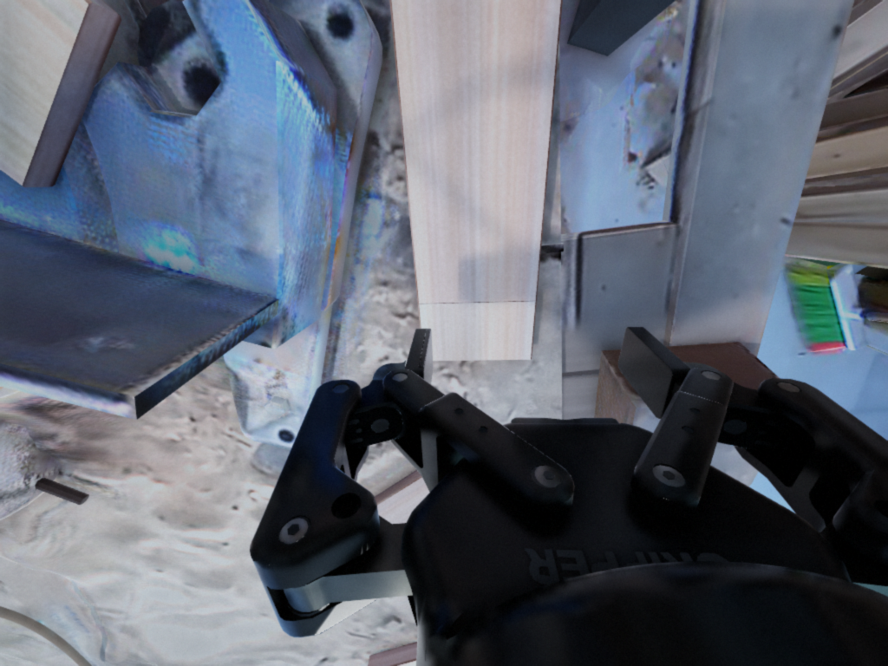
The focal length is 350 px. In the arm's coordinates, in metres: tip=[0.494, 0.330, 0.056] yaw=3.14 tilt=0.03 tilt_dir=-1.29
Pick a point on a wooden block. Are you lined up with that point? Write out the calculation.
Wooden block: pixel (493, 48)
Going straight down, the gripper lands at: (508, 298)
Gap right in the picture ≈ -0.014 m
Gap up in the picture ≈ 0.125 m
Picture right, in the arm's axes = (cos(yaw), sin(yaw)) = (cos(3.14), sin(3.14)) = (-1.000, 0.002)
Picture up, in the arm's axes = (-sin(yaw), cos(yaw)) = (-0.002, -1.000)
Move = gap right × picture right + gap up × picture up = -0.014 × (-1.000, 0.002) + 0.125 × (-0.002, -1.000) = (0.014, -0.125) m
New position = tip + move = (0.494, 0.330) + (0.014, -0.125) = (0.508, 0.205) m
Length of the move = √(0.014² + (-0.125)²) = 0.126 m
Lined up (within 0.02 m)? 0.126 ≥ 0.02, so no
